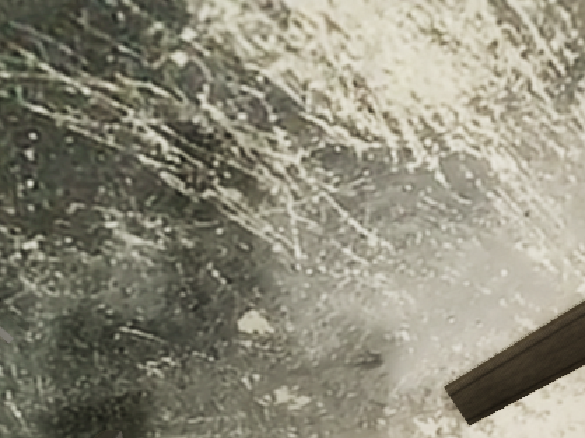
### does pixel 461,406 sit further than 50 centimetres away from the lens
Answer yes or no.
no

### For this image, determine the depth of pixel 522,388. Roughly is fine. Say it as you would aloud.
twenty centimetres

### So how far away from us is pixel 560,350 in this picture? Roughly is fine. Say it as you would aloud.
twenty centimetres

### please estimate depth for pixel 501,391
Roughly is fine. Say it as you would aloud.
twenty centimetres

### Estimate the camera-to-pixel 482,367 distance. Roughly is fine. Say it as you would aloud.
twenty centimetres

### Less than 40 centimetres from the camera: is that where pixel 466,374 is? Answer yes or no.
yes

